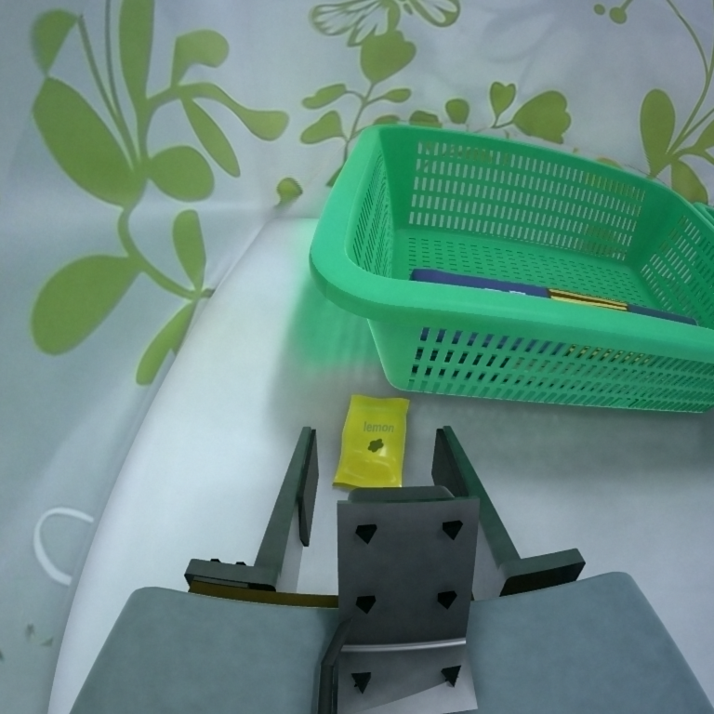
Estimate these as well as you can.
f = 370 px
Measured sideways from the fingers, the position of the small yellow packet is 0.3 in to the left.
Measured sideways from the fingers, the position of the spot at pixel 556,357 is 3.6 in to the right.
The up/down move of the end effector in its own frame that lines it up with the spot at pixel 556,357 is 1.9 in up.
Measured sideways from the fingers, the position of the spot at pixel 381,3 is 0.4 in to the right.
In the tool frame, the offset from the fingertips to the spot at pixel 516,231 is 6.0 in to the right, 4.5 in up and 8.2 in forward.
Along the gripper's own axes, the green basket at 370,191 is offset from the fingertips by 0.0 in to the left, 5.2 in up and 3.7 in forward.
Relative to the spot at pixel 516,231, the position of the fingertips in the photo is lower.
